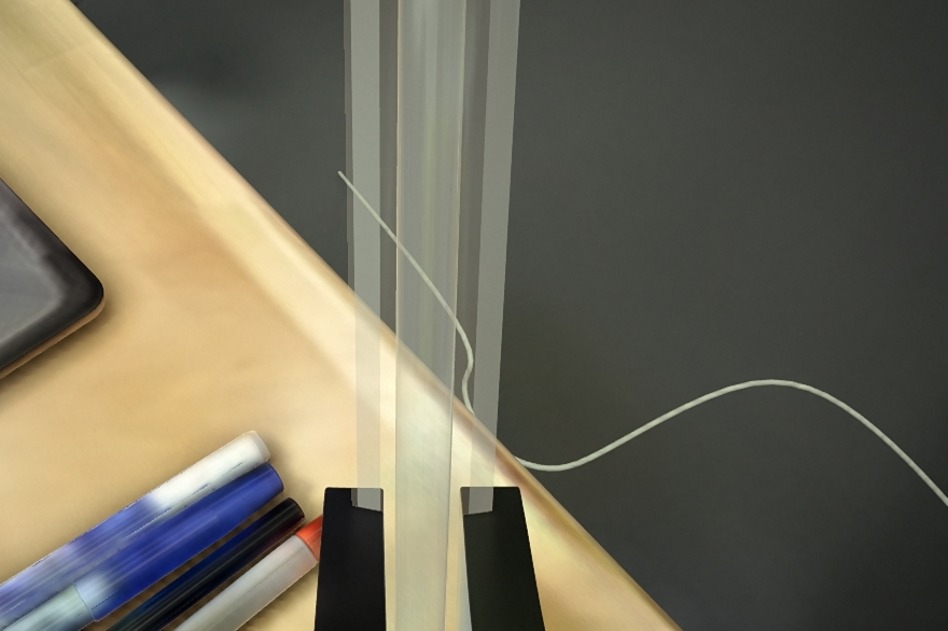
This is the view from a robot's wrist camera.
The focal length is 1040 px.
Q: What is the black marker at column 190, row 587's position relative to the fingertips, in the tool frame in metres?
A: left: 0.058 m, down: 0.098 m and forward: 0.116 m
